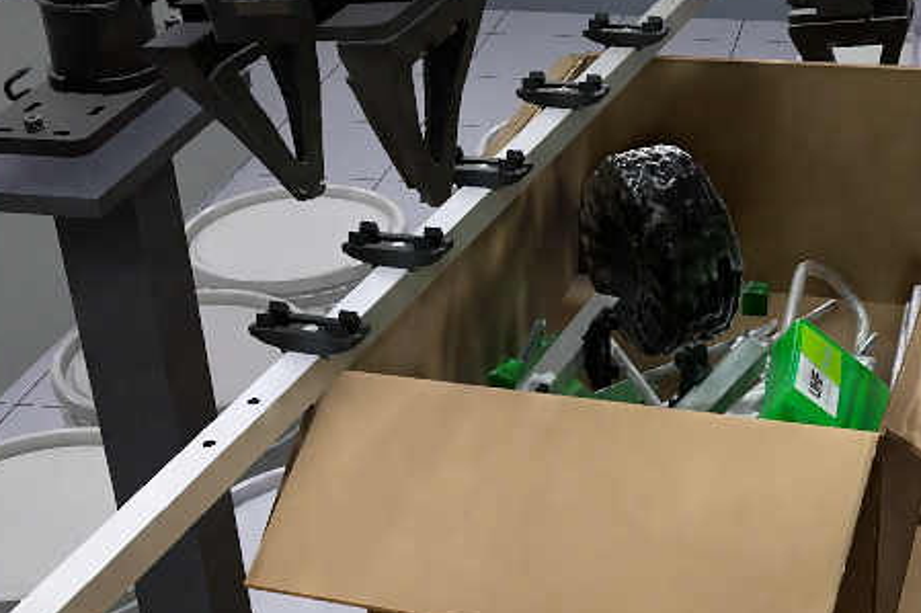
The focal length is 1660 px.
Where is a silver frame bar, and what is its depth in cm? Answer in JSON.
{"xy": [78, 593], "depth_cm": 49.0}
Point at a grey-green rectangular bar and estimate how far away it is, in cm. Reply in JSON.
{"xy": [721, 388], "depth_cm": 78.7}
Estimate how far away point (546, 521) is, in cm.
56.9
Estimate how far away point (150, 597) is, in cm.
115.7
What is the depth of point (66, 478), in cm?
171.2
